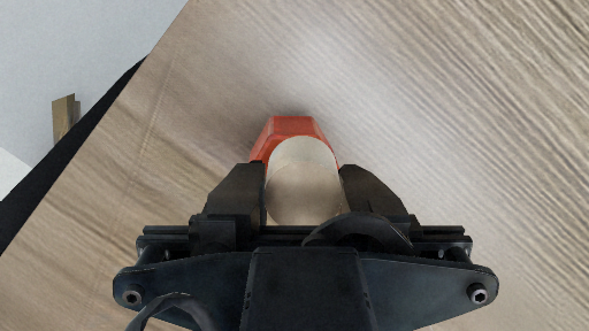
Pixel x=106, y=198 has a depth from the camera of 25.2 centimeters.
The nearer to the camera, of pixel x=579, y=156 and pixel x=443, y=310, is pixel x=443, y=310.
From where the picture was taken, pixel x=460, y=277 is about 12.4 centimeters away.
The range from the camera to pixel x=152, y=183 is 25.0 centimeters.
From pixel x=443, y=310 to pixel x=448, y=102 it is 14.0 centimeters.
